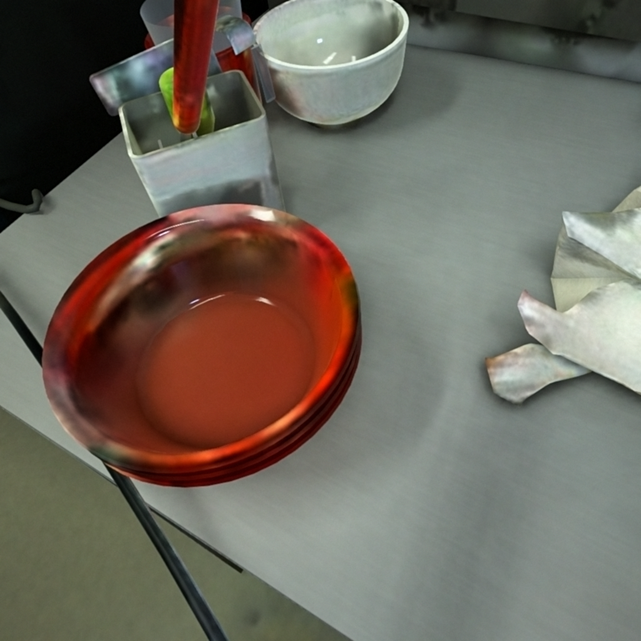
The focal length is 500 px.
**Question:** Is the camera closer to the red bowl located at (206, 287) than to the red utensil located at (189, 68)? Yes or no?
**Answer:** no

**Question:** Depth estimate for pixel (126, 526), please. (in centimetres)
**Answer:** 117.9 centimetres

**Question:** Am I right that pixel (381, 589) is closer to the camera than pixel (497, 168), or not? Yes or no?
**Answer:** yes

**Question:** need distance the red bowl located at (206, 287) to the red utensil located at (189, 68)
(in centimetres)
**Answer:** 12.5 centimetres

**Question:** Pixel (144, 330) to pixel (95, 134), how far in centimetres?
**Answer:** 34.0 centimetres

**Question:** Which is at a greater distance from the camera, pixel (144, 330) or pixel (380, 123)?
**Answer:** pixel (380, 123)

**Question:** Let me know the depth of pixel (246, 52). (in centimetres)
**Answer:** 41.4 centimetres

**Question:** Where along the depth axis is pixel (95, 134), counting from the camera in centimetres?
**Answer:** 53.6 centimetres

